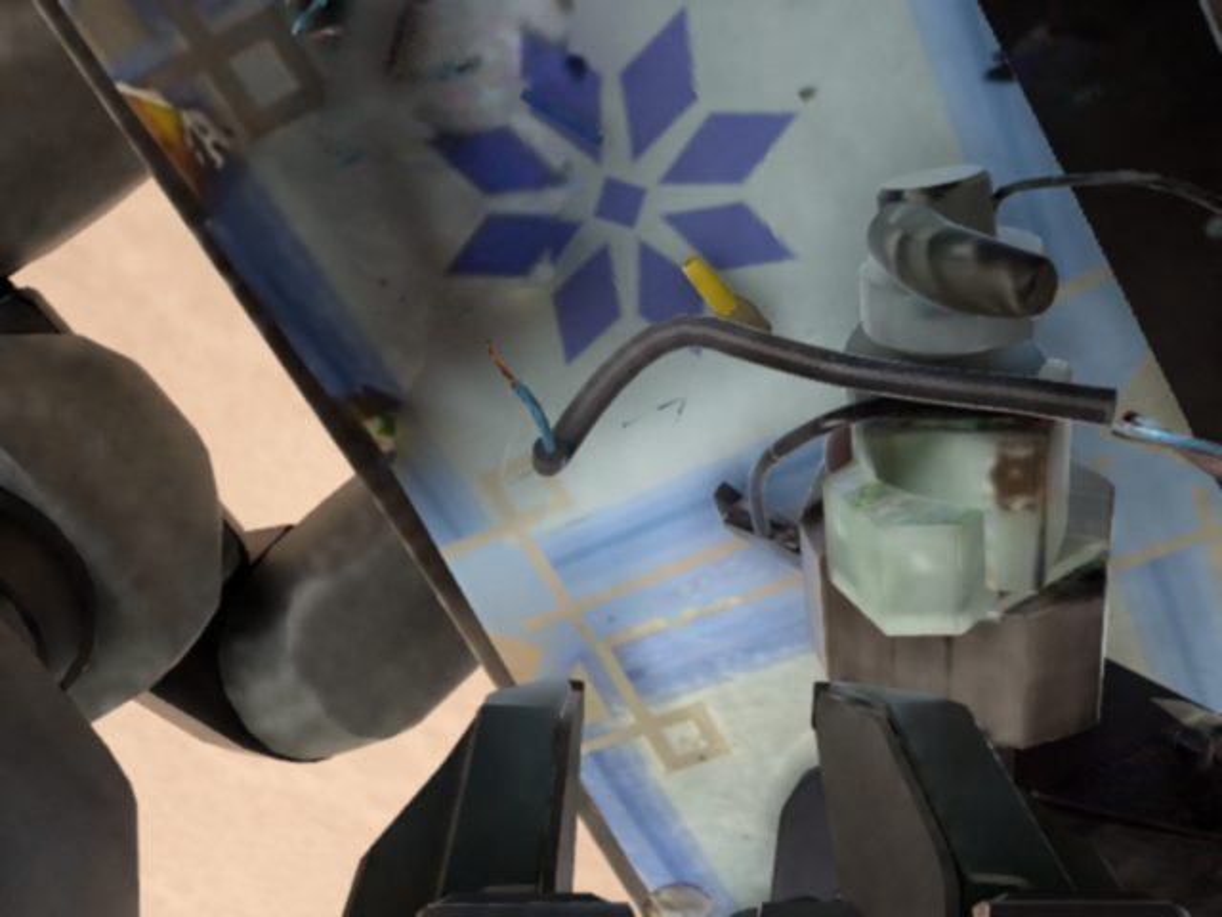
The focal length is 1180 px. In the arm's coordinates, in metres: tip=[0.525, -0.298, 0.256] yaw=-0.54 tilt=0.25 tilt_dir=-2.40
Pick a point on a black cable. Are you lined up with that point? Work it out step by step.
Black cable: pixel (846, 373)
Going straight down, the gripper lands at: (699, 218)
Offset right in the picture ≈ 0.029 m
Offset up in the picture ≈ -0.005 m
Picture right, in the arm's axes = (cos(yaw), sin(yaw)) = (cos(-0.54), sin(-0.54)) = (0.858, -0.514)
Picture up, in the arm's axes = (-sin(yaw), cos(yaw)) = (0.514, 0.858)
Move = offset right · picture right + offset up · picture up = 0.029 · (0.858, -0.514) + (-0.005) · (0.514, 0.858) = (0.022, -0.019) m
New position = tip + move = (0.525, -0.298) + (0.022, -0.019) = (0.547, -0.317) m
Length of the move = √(0.022² + (-0.019)²) = 0.029 m
Lined up (within 0.02 m)? 0.029 ≥ 0.02, so no
